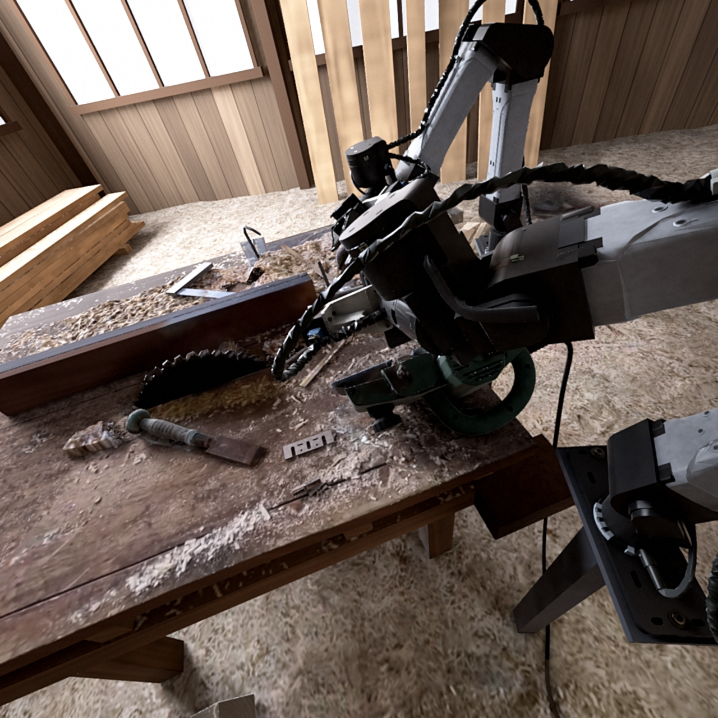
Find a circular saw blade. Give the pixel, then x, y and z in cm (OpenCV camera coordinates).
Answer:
(179, 385), at (-34.9, 5.1, 67.1)

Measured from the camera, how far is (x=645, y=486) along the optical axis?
0.291 meters

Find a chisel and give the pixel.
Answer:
[219,449]

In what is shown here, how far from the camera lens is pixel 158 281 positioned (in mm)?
1311

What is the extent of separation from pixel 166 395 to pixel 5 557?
0.313 metres

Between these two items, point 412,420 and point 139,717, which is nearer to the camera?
point 412,420

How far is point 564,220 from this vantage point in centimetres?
22.5

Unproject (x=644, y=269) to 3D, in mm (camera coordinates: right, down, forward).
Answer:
(150, -47, 182)

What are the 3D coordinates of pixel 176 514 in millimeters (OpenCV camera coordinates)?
(-272, 232, 515)

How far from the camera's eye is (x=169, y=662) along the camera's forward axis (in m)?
0.894

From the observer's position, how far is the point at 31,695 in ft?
3.257

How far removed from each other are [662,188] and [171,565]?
0.616 metres

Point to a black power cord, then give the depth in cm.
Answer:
[555, 444], 75.3 cm

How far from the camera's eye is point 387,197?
0.257m

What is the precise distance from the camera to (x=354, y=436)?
1.842 feet

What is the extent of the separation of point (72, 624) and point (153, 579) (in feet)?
0.329

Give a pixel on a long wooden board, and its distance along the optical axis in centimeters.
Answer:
[25,378], 68.9 centimeters

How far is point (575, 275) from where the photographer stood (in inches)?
7.56

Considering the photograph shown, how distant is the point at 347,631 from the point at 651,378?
1477 mm

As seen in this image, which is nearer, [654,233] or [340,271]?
[654,233]

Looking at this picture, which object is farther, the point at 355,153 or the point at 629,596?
the point at 355,153
